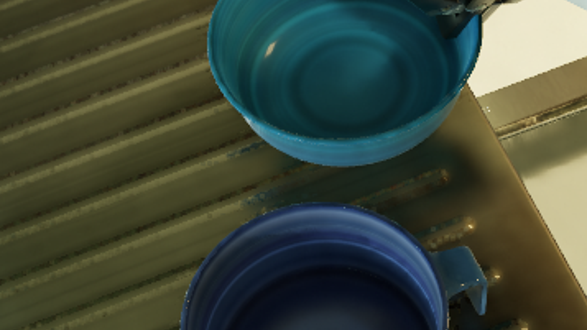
how far away is the dark blue round container at pixel (365, 327) from the camera in this shot
Give it in centimetres. Answer in JSON.
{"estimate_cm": 55.1}
What's the range from the camera to the spot at (222, 69) (centimetres)? Answer in JSON.
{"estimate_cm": 55.2}
Along the viewing direction, how far away is the spot at (247, 53) (centimetres)? Answer in JSON.
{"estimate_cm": 58.4}
How much distance separates the camera from the spot at (201, 87) (centimetres)? Answer in JSON.
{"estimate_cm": 64.1}
Report the point-to-point distance between the spot at (69, 150) and the dark blue round container at pixel (365, 327). Give it in centimetres. Answer in JSON.
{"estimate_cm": 18.0}
Range to the spot at (362, 32) (centimetres)? Answer in JSON.
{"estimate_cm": 59.5}
